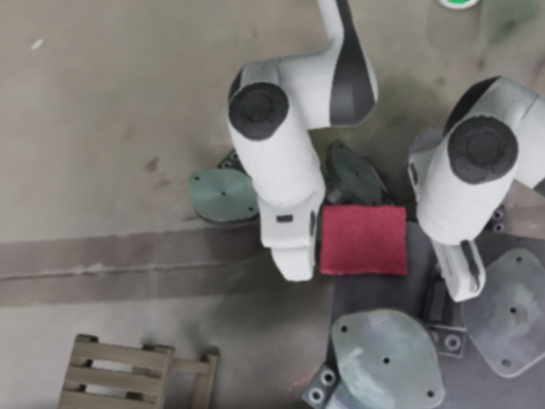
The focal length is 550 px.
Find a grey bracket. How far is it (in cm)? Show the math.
Pixel: (388, 343)
Endpoints: (332, 335), (423, 408)
Apparent size = √((423 - 332)² + (408 - 335)²) = 117 px
Actual size ≈ 15.5 cm
Depth = focal length · actual size / apparent size = 550 · 15.5 / 117 = 72.9 cm
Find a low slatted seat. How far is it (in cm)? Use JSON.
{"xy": [146, 395], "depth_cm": 90.4}
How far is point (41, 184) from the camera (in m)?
1.311
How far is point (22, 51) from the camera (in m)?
1.431
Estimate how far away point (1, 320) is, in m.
1.220
